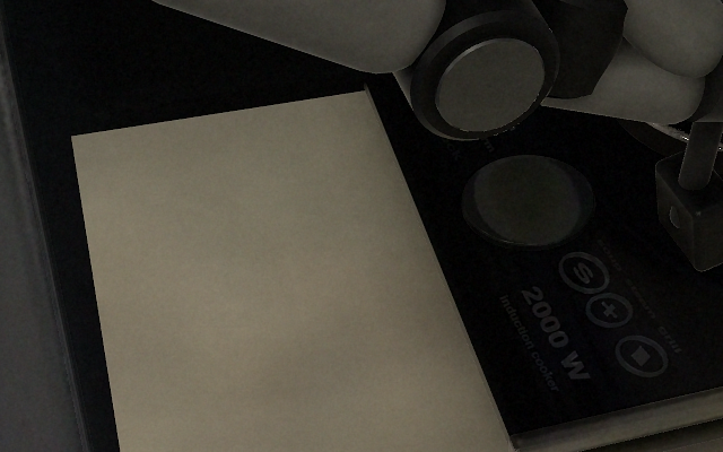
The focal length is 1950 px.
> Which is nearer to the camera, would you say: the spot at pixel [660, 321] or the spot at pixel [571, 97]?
The spot at pixel [571, 97]
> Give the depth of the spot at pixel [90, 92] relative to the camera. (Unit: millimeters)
1334 mm
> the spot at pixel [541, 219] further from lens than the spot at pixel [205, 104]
No
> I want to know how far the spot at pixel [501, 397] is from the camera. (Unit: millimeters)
958 mm
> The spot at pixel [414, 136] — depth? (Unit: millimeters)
1100 mm
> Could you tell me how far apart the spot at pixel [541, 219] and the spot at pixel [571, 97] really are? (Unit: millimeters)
215 mm
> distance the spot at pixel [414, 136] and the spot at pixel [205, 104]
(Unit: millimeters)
300 mm
